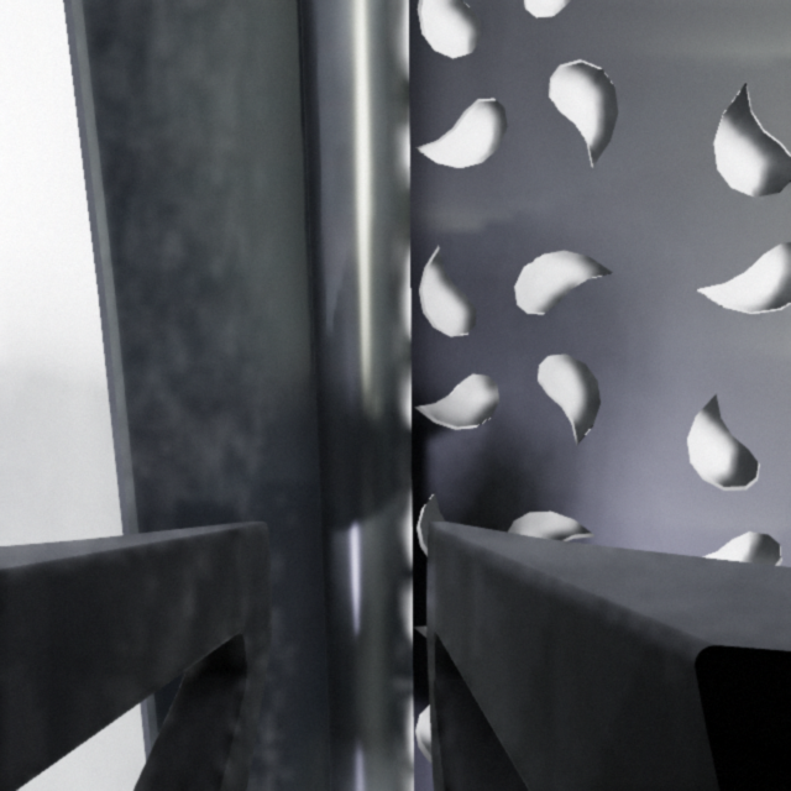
which way to nudge the arm for the spot at pixel 462,427, left or right
right
If I want the fingers aimed exactly at the rod at 363,429, how do I shift them without going forward, in mm? Use signs: + is right and down.
+1, -15
What do the fingertips have to move, sideways, up/down and forward/back, to reach the spot at pixel 350,127, in mm? Positive means right and down and forward.
+0, -50, +10
Along the line the hand is pointing, how far ahead of the fingertips does the rod at 363,429 lie, in mm?
10
What is the Euclidean distance from the gripper fingertips to the spot at pixel 341,448, in mm?
16
How far forward is the spot at pixel 462,427, measured from the fingertips along where the gripper points, in mm?
18
